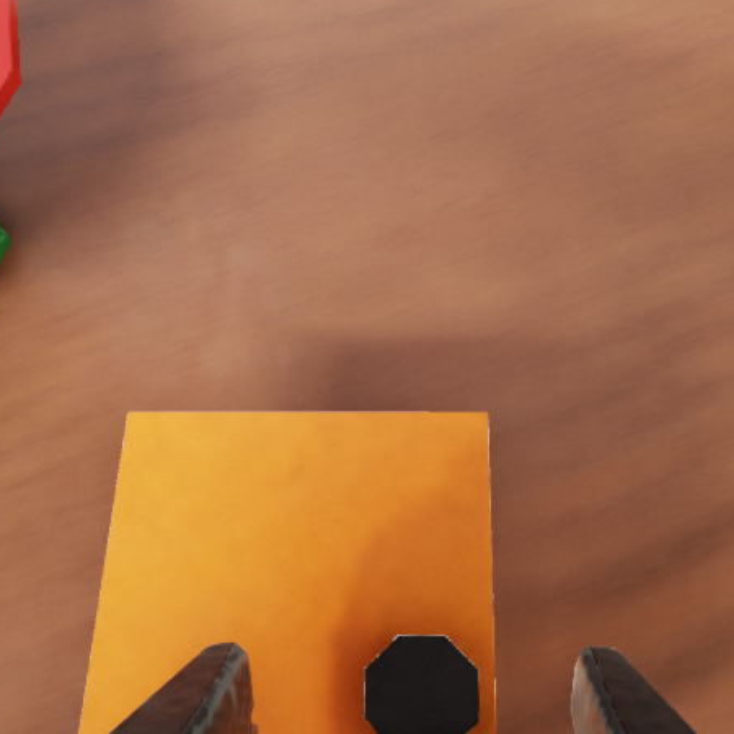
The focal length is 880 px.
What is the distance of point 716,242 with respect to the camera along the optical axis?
0.215 meters

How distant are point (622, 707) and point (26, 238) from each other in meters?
0.199

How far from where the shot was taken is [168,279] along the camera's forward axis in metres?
0.222

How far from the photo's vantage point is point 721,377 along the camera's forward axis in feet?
0.656

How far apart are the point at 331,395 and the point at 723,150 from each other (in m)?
0.121

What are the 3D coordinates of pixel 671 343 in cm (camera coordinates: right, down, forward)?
(7.2, -0.6, 20.4)

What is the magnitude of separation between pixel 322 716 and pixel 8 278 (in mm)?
152

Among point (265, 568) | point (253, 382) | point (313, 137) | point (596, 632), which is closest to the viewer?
point (265, 568)

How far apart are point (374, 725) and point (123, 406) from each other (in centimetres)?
12.3

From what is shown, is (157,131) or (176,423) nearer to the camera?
(176,423)

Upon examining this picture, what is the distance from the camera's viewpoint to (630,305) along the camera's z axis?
0.210m

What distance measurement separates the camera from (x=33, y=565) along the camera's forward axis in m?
0.193

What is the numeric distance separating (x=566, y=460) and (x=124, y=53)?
170 mm

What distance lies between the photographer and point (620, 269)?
21.4 centimetres

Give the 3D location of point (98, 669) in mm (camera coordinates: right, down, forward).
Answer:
(-38, 43, 125)

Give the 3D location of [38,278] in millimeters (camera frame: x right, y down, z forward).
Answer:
(-83, -22, 225)

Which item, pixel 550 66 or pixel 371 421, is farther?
pixel 550 66

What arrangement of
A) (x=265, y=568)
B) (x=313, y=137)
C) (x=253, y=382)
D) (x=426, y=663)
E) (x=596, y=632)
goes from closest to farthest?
(x=426, y=663) → (x=265, y=568) → (x=596, y=632) → (x=253, y=382) → (x=313, y=137)

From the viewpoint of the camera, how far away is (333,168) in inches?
9.18

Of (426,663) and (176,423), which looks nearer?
(426,663)

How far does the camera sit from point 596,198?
22.4cm

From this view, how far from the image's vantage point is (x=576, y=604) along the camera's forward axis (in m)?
0.180

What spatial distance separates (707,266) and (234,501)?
13.7cm
